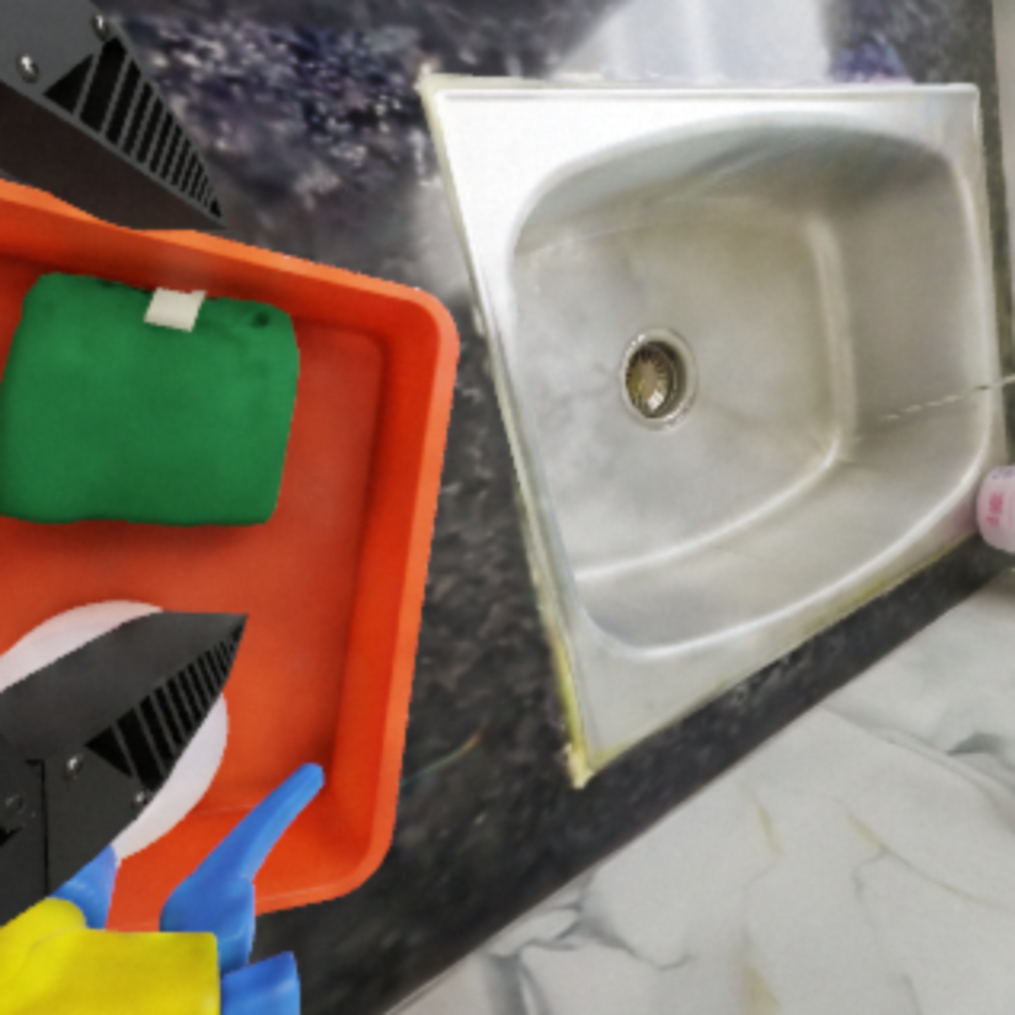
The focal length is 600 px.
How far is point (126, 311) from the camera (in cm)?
25.5
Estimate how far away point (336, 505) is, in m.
0.334
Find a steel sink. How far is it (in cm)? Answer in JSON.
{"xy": [802, 496], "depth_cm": 75.0}
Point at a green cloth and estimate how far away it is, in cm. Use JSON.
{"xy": [103, 381], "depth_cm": 24.4}
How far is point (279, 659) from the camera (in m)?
0.324
